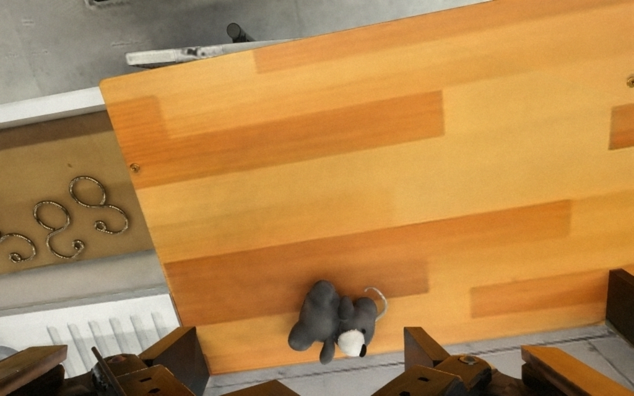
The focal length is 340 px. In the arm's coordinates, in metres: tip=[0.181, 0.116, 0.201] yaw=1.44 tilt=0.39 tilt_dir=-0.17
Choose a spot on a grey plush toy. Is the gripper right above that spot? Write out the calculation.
Grey plush toy: pixel (337, 319)
Spot straight below the gripper: (309, 241)
Gap right in the picture ≈ 0.020 m
Gap up in the picture ≈ -0.052 m
Picture right, in the arm's axes = (cos(yaw), sin(yaw)) = (cos(1.44), sin(1.44)) = (0.130, 0.991)
Picture up, in the arm's axes = (-sin(yaw), cos(yaw)) = (-0.991, 0.130)
Move = gap right · picture right + gap up · picture up = 0.020 · (0.130, 0.991) + (-0.052) · (-0.991, 0.130) = (0.054, 0.013) m
Target = tip + move = (0.181, 0.116) + (0.054, 0.013) = (0.235, 0.129) m
Distance to move = √(0.054² + 0.013²) = 0.056 m
Lined up (within 0.02 m)? 0.056 ≥ 0.02, so no
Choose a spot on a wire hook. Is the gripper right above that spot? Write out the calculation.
Wire hook: pixel (10, 256)
Spot straight below the gripper: (309, 241)
Gap right in the picture ≈ -0.329 m
Gap up in the picture ≈ -0.061 m
Picture right, in the arm's axes = (cos(yaw), sin(yaw)) = (cos(1.44), sin(1.44)) = (0.130, 0.991)
Picture up, in the arm's axes = (-sin(yaw), cos(yaw)) = (-0.991, 0.130)
Move = gap right · picture right + gap up · picture up = -0.329 · (0.130, 0.991) + (-0.061) · (-0.991, 0.130) = (0.018, -0.334) m
Target = tip + move = (0.181, 0.116) + (0.018, -0.334) = (0.199, -0.218) m
Distance to move = √(0.018² + (-0.334)²) = 0.334 m
Lined up (within 0.02 m)? 0.334 ≥ 0.02, so no
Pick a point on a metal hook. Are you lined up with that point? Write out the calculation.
Metal hook: pixel (64, 228)
Spot straight below the gripper: (309, 241)
Gap right in the picture ≈ -0.262 m
Gap up in the picture ≈ -0.027 m, ignoring height (the point only appears above the landing spot because of the viewpoint)
Picture right, in the arm's axes = (cos(yaw), sin(yaw)) = (cos(1.44), sin(1.44)) = (0.130, 0.991)
Picture up, in the arm's axes = (-sin(yaw), cos(yaw)) = (-0.991, 0.130)
Move = gap right · picture right + gap up · picture up = -0.262 · (0.130, 0.991) + (-0.027) · (-0.991, 0.130) = (-0.007, -0.263) m
Target = tip + move = (0.181, 0.116) + (-0.007, -0.263) = (0.174, -0.147) m
Distance to move = √((-0.007)² + (-0.263)²) = 0.263 m
Lined up (within 0.02 m)? 0.263 ≥ 0.02, so no
